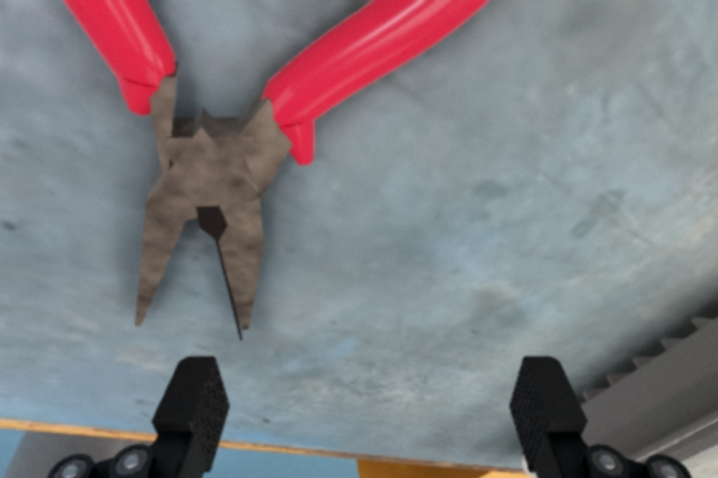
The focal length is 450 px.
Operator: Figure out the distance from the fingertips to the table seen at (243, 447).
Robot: 5.7 inches
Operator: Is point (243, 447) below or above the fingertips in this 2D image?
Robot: below
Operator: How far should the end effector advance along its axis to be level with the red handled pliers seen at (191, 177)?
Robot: 0.8 inches
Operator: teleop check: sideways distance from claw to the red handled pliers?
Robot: 1.5 inches to the left
